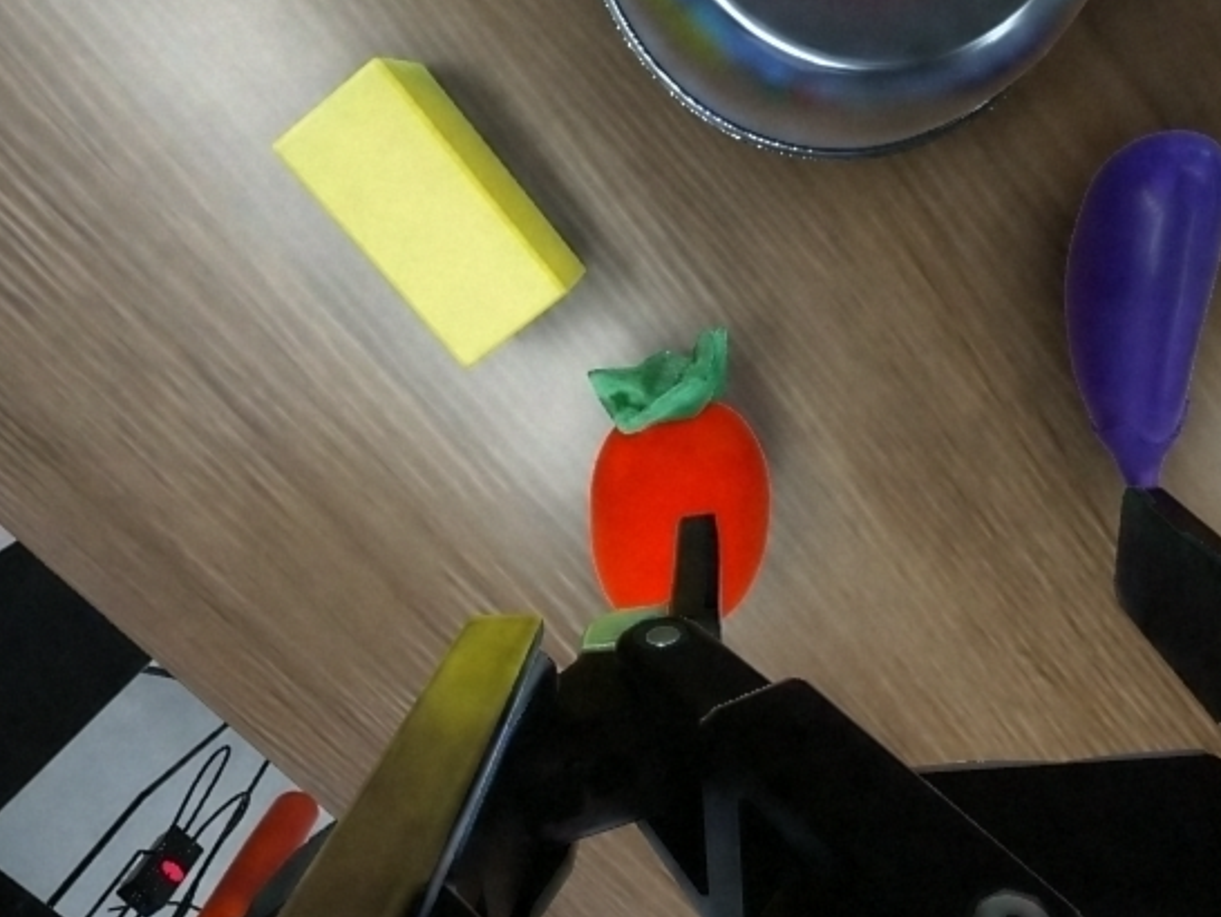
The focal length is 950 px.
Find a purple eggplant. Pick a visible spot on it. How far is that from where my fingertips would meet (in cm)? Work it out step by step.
Where the fingertips would meet: at (914, 532), depth ≈ 17.0 cm
Purple eggplant: at (1119, 314), depth ≈ 21.1 cm
Forward = object depth - fingertip depth = 21.1 - 17.0 = 4.1 cm
Right of the fingertips ≈ 5.3 cm
Down from the fingertips ≈ -4.3 cm
Distance = √(forward² + right² + down²) = √(4.1² + 5.3² + (-4.3)²) = 8.0 cm
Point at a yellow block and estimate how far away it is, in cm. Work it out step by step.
Location: (379, 173)
Opposite edges: (334, 91), (529, 321)
Span in the image = √((529 - 334)² + (321 - 91)²) = 302 px
Real span ≈ 5.9 cm
Depth = focal length · real span / span in the image = 950 · 5.9 / 302 = 18.6 cm
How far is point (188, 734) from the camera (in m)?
1.07
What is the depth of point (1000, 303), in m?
0.24
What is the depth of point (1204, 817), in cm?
8.6
